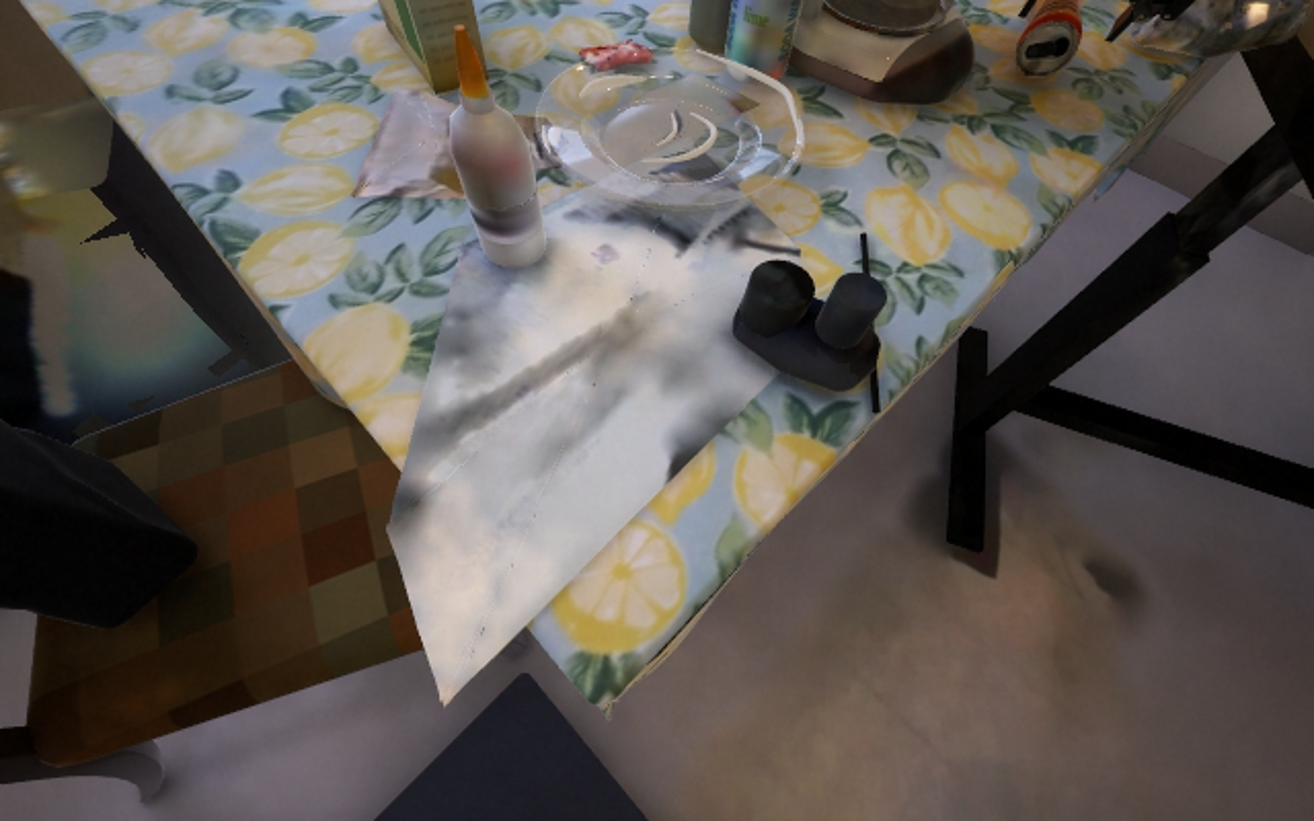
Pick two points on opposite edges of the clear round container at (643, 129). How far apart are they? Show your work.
True size ≈ 23.5 cm
Endpoints: (536, 129), (804, 129)
Apparent size = 804 - 536 = 268 px
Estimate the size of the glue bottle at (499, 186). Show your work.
True size ≈ 11.0 cm
Endpoints: (477, 98), (520, 268)
Apparent size = √((520 - 477)² + (268 - 98)²) = 175 px
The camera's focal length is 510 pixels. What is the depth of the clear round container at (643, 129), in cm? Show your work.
Distance = focal length × true size / apparent size = 510 × 23.5 / 268 = 44.7 cm
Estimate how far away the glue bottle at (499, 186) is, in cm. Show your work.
Distance = focal length × true size / apparent size = 510 × 11.0 / 175 = 32.1 cm
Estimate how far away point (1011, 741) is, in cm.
90.6
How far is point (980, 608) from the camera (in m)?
1.02
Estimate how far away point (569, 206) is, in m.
0.41
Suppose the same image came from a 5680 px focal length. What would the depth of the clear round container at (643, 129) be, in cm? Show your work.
Distance = focal length × true size / apparent size = 5680 × 23.5 / 268 = 498.1 cm
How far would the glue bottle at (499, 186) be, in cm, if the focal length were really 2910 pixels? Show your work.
Distance = focal length × true size / apparent size = 2910 × 11.0 / 175 = 182.9 cm
